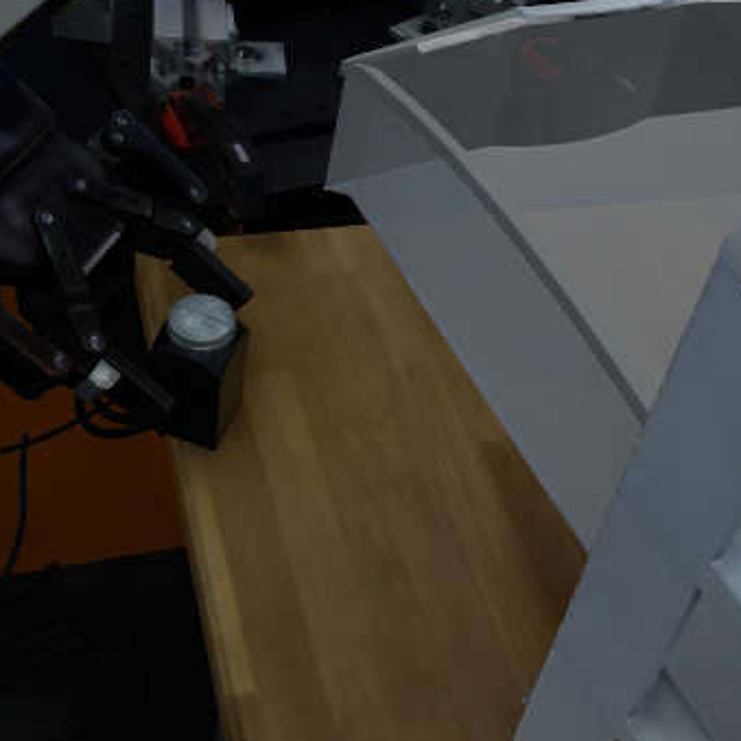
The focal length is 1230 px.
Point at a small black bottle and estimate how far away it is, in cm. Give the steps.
Location: (208, 377)
Endpoints: (148, 366), (244, 376)
Apparent span = √((244 − 148)² + (376 − 366)²) = 97 px
Physical span ≈ 4.7 cm
Depth = focal length × physical span ÷ apparent span = 1230 × 4.7 ÷ 97 = 59.6 cm
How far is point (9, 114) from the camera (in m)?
0.509
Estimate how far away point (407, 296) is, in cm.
67.5
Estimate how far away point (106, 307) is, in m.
0.742
